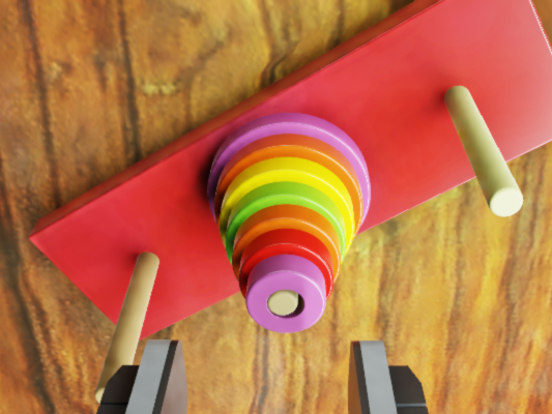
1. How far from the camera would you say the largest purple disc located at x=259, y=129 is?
0.200 m, roughly.
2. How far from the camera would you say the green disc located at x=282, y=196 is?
0.181 m, roughly.
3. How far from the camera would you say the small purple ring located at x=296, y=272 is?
0.164 m, roughly.
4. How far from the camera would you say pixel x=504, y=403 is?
0.290 m, roughly.
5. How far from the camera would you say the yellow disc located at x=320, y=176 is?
0.188 m, roughly.
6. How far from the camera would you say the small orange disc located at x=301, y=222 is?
0.175 m, roughly.
